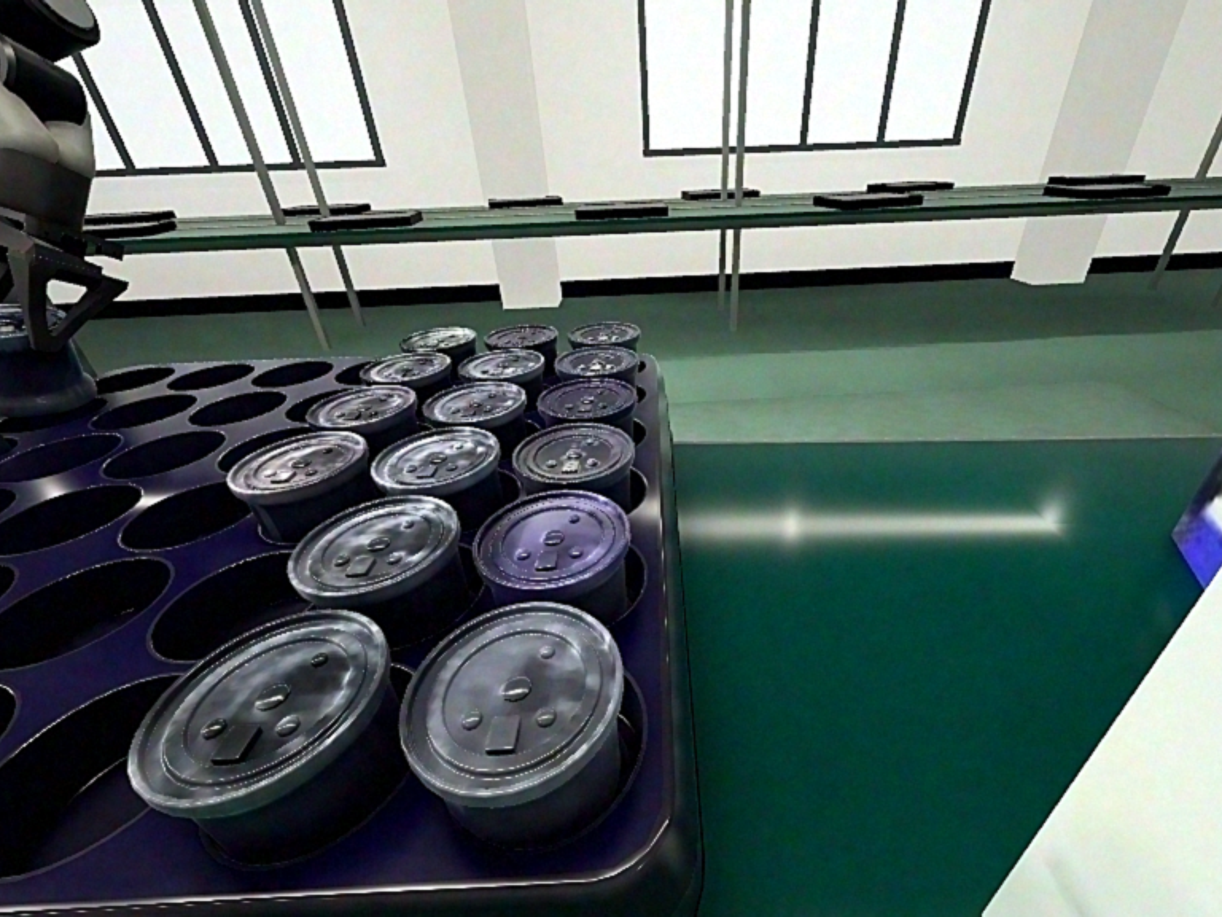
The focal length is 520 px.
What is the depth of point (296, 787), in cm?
15.4
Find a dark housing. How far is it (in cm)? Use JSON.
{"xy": [50, 390], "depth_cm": 43.9}
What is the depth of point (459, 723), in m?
0.164
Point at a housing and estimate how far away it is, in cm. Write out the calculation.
Pixel: (498, 757)
Edges: (401, 737), (617, 717)
Size in the image = √((617 − 401)² + (737 − 717)²) = 217 px
True size ≈ 6.6 cm
Depth = focal length × true size ÷ size in the image = 520 × 6.6 ÷ 217 = 15.8 cm
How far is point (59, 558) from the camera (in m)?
0.290
